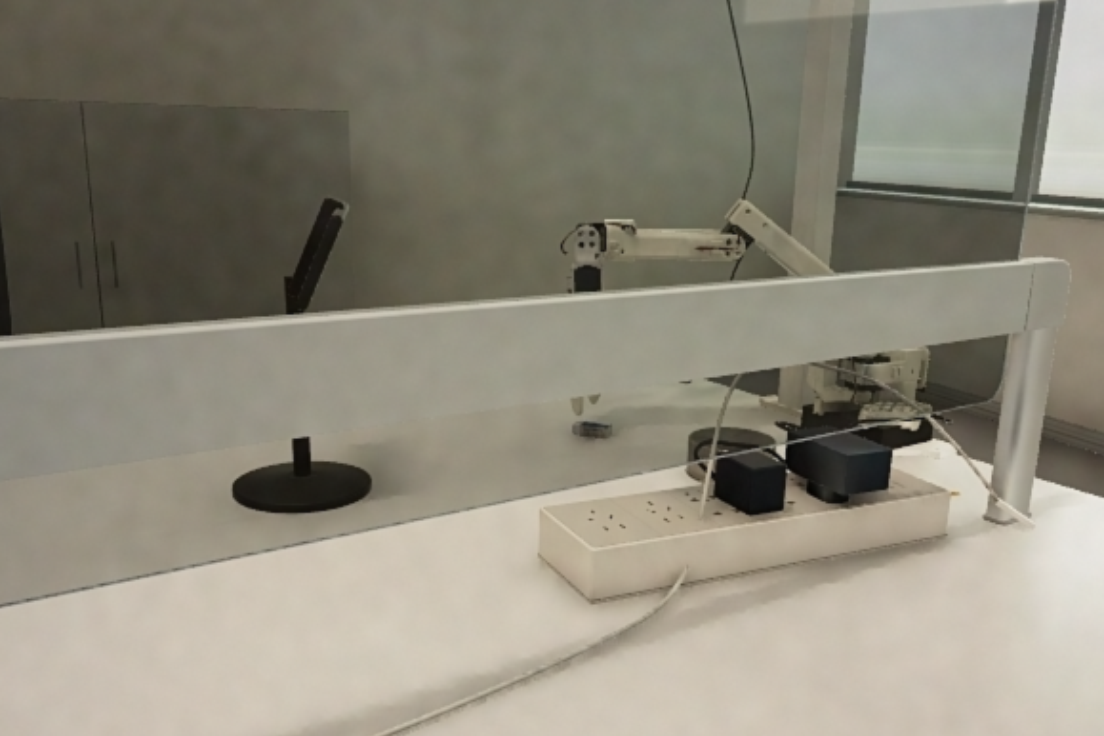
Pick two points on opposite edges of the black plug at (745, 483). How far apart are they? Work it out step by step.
True span ~ 5.3 cm
Edges: (713, 487), (785, 479)
Span in the image = sqrt((785 - 713)**2 + (487 - 479)**2) = 72 px
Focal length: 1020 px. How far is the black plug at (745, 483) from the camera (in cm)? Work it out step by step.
Distance from the camera = focal length * true span / span in the image = 1020 * 5.3 / 72 = 75.1 cm
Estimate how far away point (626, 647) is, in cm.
58.9
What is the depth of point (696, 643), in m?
0.596
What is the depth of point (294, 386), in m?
0.431
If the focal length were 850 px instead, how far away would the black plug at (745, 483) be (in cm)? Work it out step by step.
Distance from the camera = focal length * true span / span in the image = 850 * 5.3 / 72 = 62.6 cm
